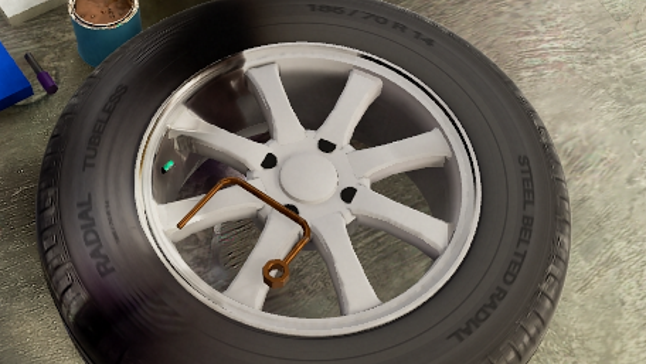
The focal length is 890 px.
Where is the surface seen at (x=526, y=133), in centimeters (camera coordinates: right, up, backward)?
(23.9, 5.7, -105.3)

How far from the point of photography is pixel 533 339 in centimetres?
93.6

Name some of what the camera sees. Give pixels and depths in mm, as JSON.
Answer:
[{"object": "rusty brown pipe", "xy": [284, 264], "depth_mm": 936}, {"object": "punch", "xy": [50, 82], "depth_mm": 1248}, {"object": "car wheel", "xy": [499, 272], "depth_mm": 951}]

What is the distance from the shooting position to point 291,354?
88.6cm

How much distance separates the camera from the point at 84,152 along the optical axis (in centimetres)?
99.4

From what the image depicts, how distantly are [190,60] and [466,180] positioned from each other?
1.190ft

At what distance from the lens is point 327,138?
104.8cm

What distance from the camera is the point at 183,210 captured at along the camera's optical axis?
97.9 centimetres

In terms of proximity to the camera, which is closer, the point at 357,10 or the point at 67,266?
the point at 67,266

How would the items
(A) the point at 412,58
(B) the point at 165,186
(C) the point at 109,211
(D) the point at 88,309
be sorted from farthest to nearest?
(A) the point at 412,58 > (B) the point at 165,186 > (C) the point at 109,211 > (D) the point at 88,309

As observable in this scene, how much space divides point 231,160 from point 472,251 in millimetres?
292

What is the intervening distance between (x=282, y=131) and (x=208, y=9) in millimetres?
205

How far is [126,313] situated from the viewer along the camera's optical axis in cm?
88.8

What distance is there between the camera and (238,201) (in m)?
0.988

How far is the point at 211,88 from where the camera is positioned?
1.080 m

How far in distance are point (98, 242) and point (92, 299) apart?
0.208ft

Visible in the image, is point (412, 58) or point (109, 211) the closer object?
point (109, 211)

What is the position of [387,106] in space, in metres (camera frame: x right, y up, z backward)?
(0.081, 0.095, -1.123)
